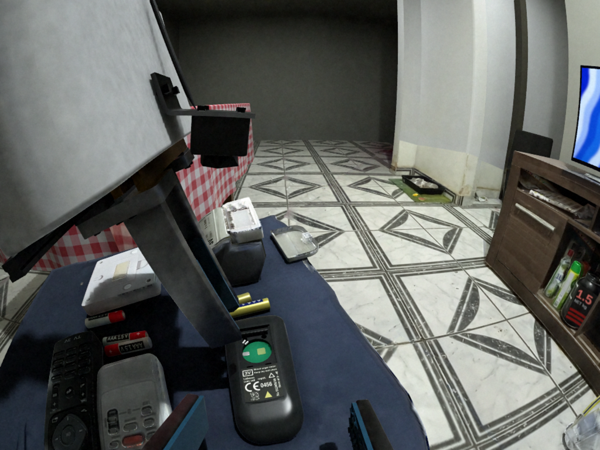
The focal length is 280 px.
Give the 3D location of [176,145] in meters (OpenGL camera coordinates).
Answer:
(-0.060, 0.039, -0.122)

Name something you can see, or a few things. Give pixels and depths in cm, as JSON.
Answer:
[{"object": "clear plastic lid", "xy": [297, 238], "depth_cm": 32.3}, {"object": "white square box", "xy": [141, 282], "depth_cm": 22.2}, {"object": "black remote control", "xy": [73, 376], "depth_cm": 12.9}, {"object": "black glucose meter", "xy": [254, 404], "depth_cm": 13.4}]

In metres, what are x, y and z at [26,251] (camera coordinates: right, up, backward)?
(-0.064, -0.006, -0.042)

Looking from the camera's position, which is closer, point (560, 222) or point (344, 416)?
point (344, 416)

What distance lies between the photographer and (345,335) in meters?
0.201

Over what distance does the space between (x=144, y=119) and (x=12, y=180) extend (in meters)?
0.049

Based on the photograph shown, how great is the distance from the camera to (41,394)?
0.126 metres

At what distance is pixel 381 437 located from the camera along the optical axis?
77 millimetres

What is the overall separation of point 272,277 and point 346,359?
115 millimetres

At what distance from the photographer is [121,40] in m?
0.062

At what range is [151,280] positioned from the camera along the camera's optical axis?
22.3 centimetres

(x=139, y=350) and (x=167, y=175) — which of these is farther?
(x=139, y=350)

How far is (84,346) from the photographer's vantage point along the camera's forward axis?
6.06 inches

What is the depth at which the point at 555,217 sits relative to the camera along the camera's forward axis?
0.818m

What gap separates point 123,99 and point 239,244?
0.623 feet

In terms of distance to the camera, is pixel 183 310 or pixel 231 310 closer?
pixel 183 310

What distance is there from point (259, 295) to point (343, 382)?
11.3cm

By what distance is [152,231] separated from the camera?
0.342 feet
